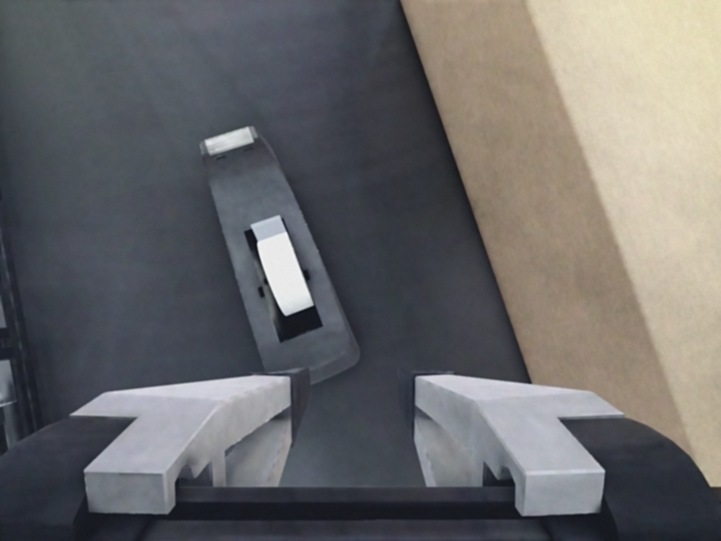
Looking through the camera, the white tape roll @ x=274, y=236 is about 0.23 metres away.
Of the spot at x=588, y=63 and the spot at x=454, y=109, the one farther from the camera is the spot at x=454, y=109.
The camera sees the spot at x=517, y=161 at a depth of 0.22 metres.
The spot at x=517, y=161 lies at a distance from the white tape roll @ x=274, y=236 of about 0.16 metres.
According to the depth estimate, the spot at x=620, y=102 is 0.17 metres from the camera.
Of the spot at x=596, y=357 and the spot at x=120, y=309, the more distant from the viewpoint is the spot at x=120, y=309.
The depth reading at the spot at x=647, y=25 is 0.18 metres.
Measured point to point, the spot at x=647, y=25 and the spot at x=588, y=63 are 0.04 metres apart.
